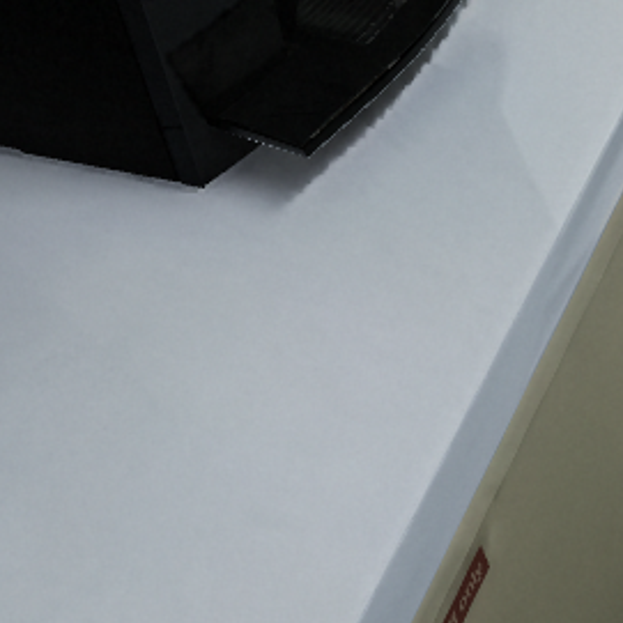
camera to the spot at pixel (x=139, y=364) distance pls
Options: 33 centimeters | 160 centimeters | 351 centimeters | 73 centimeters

73 centimeters

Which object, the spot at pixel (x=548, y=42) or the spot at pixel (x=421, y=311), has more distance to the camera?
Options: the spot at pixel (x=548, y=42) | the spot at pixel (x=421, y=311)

the spot at pixel (x=548, y=42)

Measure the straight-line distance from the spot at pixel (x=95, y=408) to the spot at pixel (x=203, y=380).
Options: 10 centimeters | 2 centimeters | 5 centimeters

5 centimeters

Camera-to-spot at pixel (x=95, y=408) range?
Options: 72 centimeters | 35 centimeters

72 centimeters

